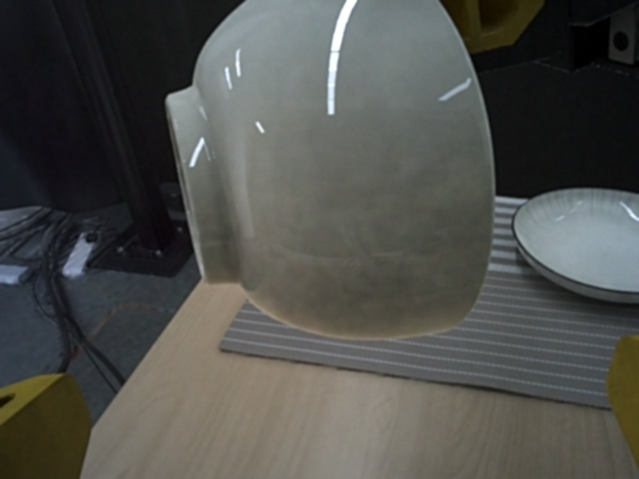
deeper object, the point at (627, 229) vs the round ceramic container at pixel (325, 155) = the point at (627, 229)
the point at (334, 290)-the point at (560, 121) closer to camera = the point at (334, 290)
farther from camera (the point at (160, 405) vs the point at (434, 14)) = the point at (160, 405)
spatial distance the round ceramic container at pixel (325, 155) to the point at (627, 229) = 0.533 m
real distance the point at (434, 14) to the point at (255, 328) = 0.392 m
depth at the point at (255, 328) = 0.477 m
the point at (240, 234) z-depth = 0.131 m
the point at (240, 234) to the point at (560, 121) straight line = 1.503 m
